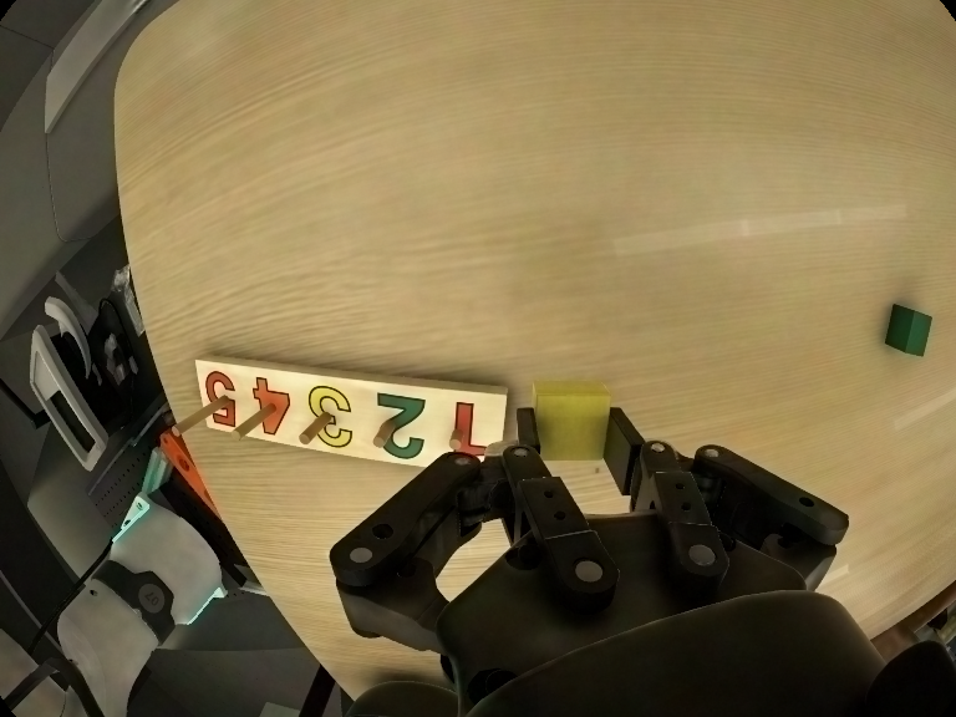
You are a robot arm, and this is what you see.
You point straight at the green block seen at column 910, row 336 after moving 266 millimetres right and 44 millimetres up.
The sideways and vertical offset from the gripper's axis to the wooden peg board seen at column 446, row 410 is 58 millimetres left and 14 millimetres down.
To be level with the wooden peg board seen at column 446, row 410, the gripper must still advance 51 millimetres.
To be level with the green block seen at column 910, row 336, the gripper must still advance 20 millimetres.
